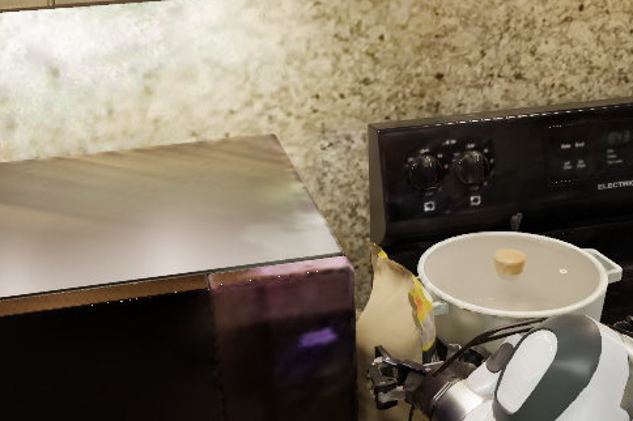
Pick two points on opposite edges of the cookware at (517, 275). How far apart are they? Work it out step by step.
Actual size ≈ 24.6 cm
Edge pixels: (418, 275), (605, 275)
Size in the image = 605 - 418 = 187 px
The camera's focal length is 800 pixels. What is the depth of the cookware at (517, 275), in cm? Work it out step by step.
Depth = focal length × actual size / size in the image = 800 × 24.6 / 187 = 105.2 cm
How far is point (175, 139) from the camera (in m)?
1.223
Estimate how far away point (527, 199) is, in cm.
123.7
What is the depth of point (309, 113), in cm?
125.0
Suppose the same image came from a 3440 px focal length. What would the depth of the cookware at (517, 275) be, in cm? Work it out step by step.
Depth = focal length × actual size / size in the image = 3440 × 24.6 / 187 = 452.5 cm
